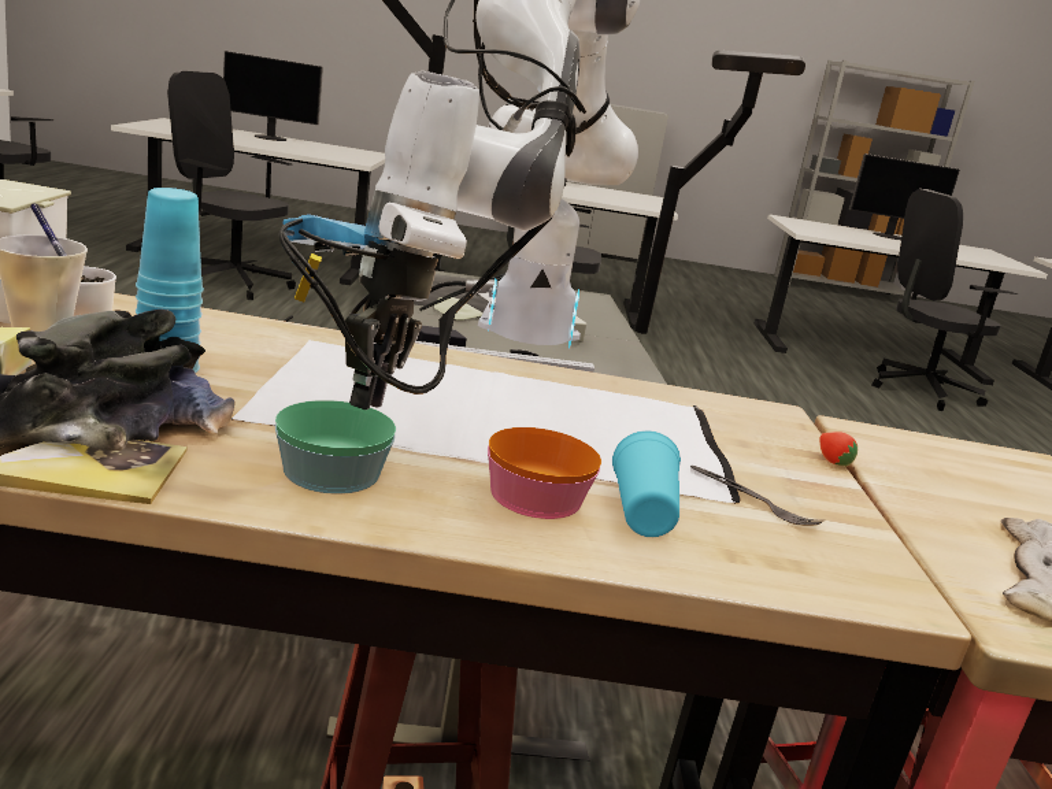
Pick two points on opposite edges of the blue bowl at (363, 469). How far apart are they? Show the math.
Actual size ≈ 10.1 cm
Opposite edges: (280, 456), (383, 466)
Apparent size = sqrt((383 - 280)^2 + (466 - 456)^2) = 103 px
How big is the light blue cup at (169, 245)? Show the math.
Actual size ≈ 12.7 cm
Opposite edges: (169, 188), (169, 297)
Apparent size = 297 - 188 = 109 px
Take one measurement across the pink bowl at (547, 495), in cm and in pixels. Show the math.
Actual size ≈ 9.9 cm
Opposite edges: (490, 477), (584, 497)
Apparent size = sqrt((584 - 490)^2 + (497 - 477)^2) = 96 px
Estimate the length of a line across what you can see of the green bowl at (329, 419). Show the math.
Actual size ≈ 12.2 cm
Opposite edges: (276, 428), (395, 428)
Apparent size = 395 - 276 = 119 px
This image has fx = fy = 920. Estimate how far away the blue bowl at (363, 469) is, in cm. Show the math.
Distance = focal length * actual size / apparent size = 920 * 10.1 / 103 = 90.2 cm
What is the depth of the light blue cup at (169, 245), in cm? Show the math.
Distance = focal length * actual size / apparent size = 920 * 12.7 / 109 = 107.2 cm
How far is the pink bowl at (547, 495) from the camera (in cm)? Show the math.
Distance = focal length * actual size / apparent size = 920 * 9.9 / 96 = 94.9 cm
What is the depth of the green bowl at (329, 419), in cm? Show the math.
Distance = focal length * actual size / apparent size = 920 * 12.2 / 119 = 94.3 cm
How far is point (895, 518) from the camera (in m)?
1.085
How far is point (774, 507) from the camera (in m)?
1.043
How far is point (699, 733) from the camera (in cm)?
155.9
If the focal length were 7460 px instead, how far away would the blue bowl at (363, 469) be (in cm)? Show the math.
Distance = focal length * actual size / apparent size = 7460 * 10.1 / 103 = 731.5 cm
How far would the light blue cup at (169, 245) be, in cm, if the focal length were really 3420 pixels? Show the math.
Distance = focal length * actual size / apparent size = 3420 * 12.7 / 109 = 398.5 cm
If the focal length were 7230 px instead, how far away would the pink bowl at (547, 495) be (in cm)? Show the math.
Distance = focal length * actual size / apparent size = 7230 * 9.9 / 96 = 745.6 cm
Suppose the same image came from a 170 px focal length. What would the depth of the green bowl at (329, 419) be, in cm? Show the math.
Distance = focal length * actual size / apparent size = 170 * 12.2 / 119 = 17.4 cm
